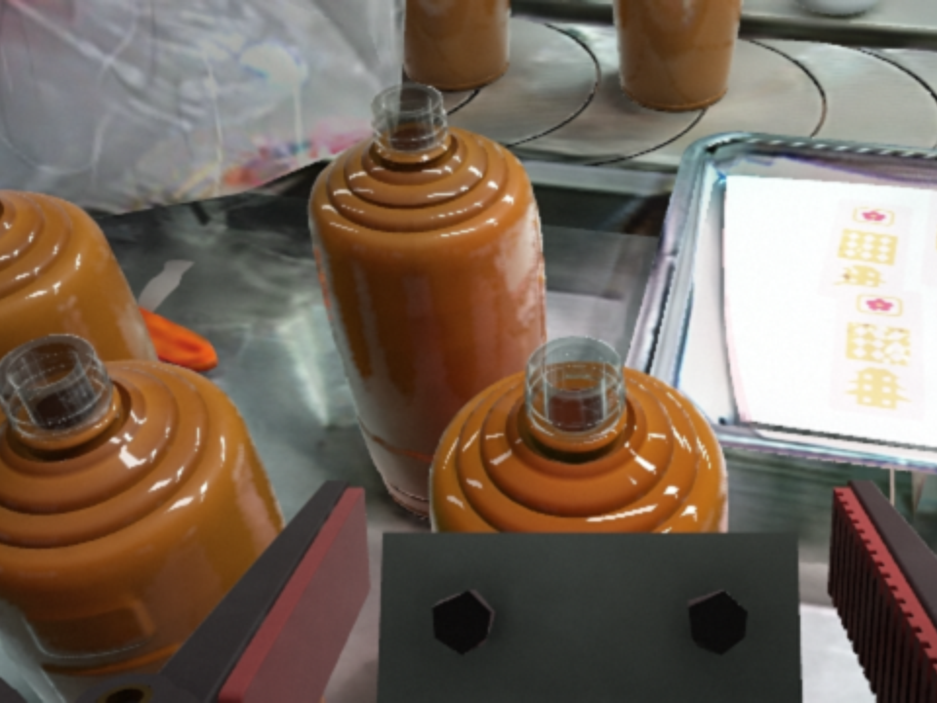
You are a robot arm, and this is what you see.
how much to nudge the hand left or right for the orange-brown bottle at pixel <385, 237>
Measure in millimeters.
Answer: left: 75 millimeters
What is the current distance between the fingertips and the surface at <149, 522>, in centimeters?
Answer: 13.4 centimeters
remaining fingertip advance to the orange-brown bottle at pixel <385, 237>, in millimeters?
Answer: 166 millimeters
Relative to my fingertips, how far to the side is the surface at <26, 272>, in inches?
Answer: left: 7.4 inches
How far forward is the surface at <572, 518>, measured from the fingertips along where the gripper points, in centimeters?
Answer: 5.1 centimeters
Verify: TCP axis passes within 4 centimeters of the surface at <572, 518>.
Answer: yes
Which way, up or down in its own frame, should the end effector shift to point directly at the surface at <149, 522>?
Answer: down
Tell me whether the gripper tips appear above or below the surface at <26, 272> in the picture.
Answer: below
